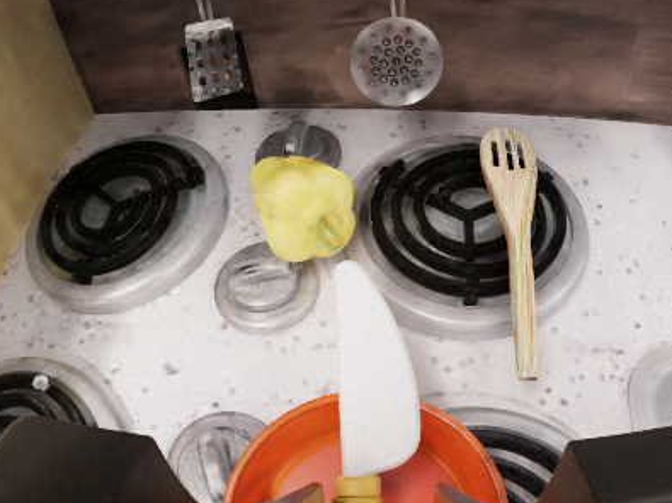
Query: Give me the in-plane correction for aiming the gripper at the yellow bell pepper near (322, 204). Give it in m.
Result: 0.028 meters to the left, 0.055 meters up.
Query: Compute the displacement from the fingertips to the stove knob near (267, 286) in the end-effector frame. Give it in m.
Result: 0.055 meters to the left, 0.016 meters up, 0.106 meters forward.
Query: how far forward must the claw go to be level with the wooden utensil near (514, 218)
Give it in m.
Result: 0.128 meters.
Query: What up/down adjustment of the end effector, in its own frame, centers it on the wooden utensil near (514, 218), in m?
Result: 0.043 meters up.
Query: Is the wooden utensil near (514, 218) to your left, gripper-wise?
Result: Nope.
Query: What is the remaining forward travel for the fingers to reach the yellow bell pepper near (322, 204), in m?
Result: 0.113 meters.
